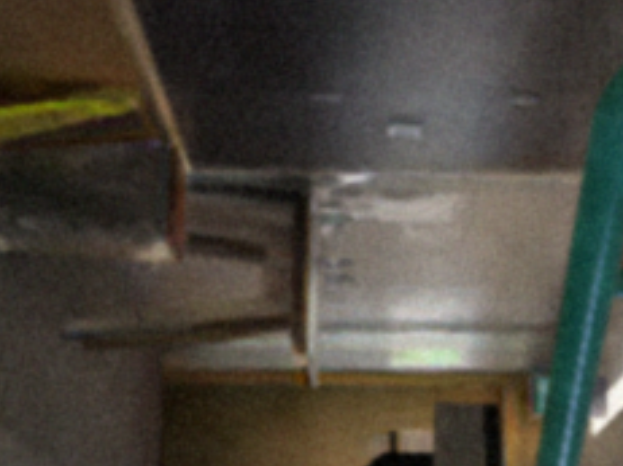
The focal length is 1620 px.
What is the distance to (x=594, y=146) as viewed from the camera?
0.238m

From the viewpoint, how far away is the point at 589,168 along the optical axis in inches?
9.54

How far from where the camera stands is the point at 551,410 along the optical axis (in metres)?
0.295

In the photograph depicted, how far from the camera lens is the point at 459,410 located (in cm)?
15.7

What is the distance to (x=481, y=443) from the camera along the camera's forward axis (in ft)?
0.491

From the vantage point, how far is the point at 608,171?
23.9cm
